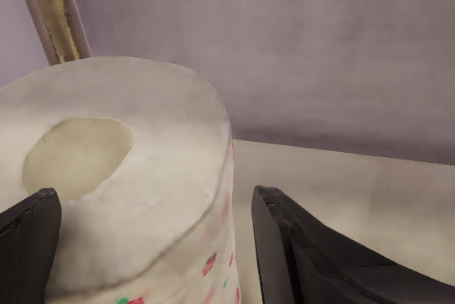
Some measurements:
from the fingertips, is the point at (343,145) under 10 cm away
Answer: No
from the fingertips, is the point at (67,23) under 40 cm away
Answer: Yes
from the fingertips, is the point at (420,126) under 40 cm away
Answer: Yes
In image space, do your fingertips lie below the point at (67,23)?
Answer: Yes
